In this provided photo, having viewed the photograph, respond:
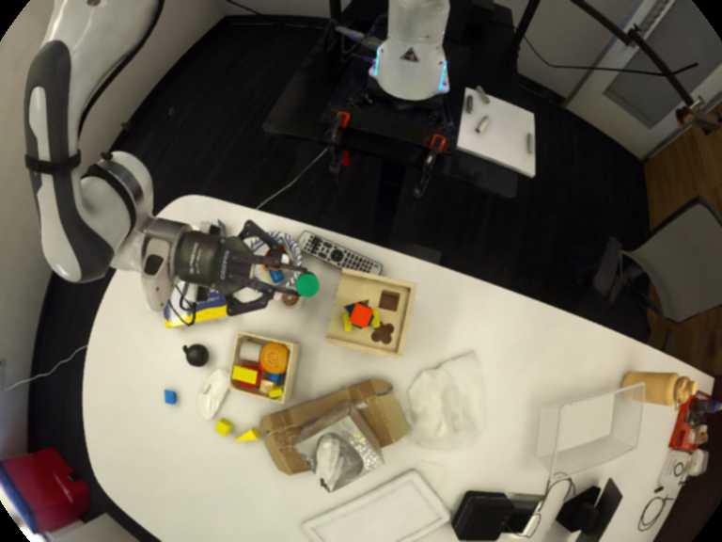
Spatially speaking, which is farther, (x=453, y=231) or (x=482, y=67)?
(x=453, y=231)

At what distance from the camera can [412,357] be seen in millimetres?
637

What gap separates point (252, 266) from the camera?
15.01 inches

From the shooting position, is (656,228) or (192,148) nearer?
(656,228)

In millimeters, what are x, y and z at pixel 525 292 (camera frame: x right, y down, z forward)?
(878, 113, 1399)

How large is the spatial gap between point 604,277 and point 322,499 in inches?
43.73

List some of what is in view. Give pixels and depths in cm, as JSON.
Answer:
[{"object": "crumpled white sheet", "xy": [437, 391], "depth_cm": 60.7}, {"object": "white slab", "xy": [501, 130], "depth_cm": 59.1}, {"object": "clear plastic container", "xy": [598, 437], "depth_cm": 56.8}, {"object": "green block", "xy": [303, 285], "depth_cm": 37.4}, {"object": "grey patterned tissue box", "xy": [349, 449], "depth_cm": 43.0}, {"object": "chair", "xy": [675, 256], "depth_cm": 66.8}]

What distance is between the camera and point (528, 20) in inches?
22.20

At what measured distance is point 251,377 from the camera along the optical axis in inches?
22.48

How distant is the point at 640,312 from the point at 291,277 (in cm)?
144.7

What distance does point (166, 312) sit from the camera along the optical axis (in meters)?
0.606

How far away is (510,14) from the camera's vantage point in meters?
0.758

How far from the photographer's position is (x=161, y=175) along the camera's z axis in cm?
159.7

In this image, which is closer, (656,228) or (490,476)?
(490,476)

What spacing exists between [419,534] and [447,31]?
1.393 meters

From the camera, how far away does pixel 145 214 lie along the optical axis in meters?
0.319

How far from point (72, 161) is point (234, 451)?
2.259 ft

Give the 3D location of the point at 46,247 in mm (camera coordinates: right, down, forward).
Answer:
(-321, -24, 177)
